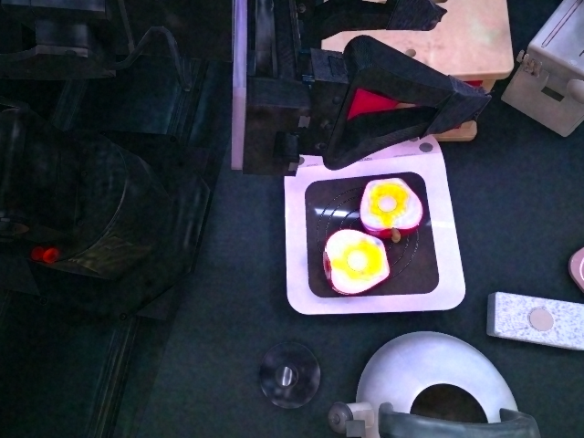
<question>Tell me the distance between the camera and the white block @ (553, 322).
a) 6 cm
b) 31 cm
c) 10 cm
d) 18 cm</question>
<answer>b</answer>
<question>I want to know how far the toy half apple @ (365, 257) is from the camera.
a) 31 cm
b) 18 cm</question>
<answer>a</answer>
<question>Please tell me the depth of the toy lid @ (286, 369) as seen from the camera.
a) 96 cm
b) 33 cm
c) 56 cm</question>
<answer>b</answer>
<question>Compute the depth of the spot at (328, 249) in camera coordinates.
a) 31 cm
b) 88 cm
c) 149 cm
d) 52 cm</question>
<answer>a</answer>
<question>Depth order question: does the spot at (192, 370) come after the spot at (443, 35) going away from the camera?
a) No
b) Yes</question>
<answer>b</answer>
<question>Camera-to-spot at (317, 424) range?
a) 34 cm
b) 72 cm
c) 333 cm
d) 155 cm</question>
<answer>a</answer>
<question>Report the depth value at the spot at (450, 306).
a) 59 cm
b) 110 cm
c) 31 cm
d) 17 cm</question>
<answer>c</answer>
